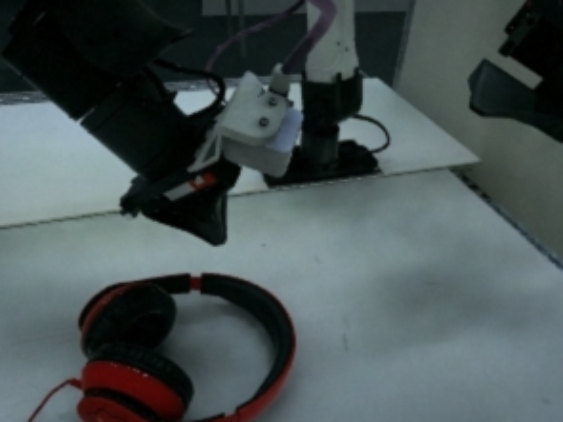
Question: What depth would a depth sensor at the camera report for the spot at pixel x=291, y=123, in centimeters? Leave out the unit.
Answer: 26.1

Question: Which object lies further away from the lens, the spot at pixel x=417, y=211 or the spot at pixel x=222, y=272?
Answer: spot at pixel x=417, y=211

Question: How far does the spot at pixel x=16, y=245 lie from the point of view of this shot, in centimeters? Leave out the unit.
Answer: 54.2

